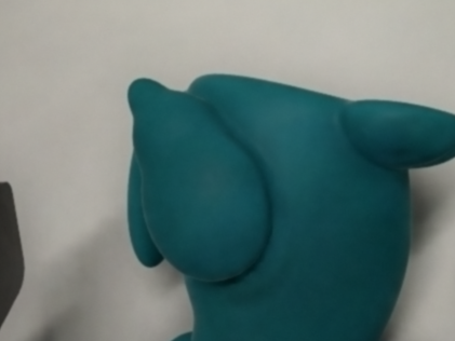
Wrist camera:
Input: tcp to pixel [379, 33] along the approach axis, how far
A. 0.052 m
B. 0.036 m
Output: A
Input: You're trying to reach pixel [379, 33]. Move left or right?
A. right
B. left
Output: A
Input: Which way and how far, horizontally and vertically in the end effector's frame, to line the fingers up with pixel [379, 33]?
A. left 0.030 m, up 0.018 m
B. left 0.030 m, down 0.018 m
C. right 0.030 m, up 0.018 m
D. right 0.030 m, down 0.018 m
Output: C
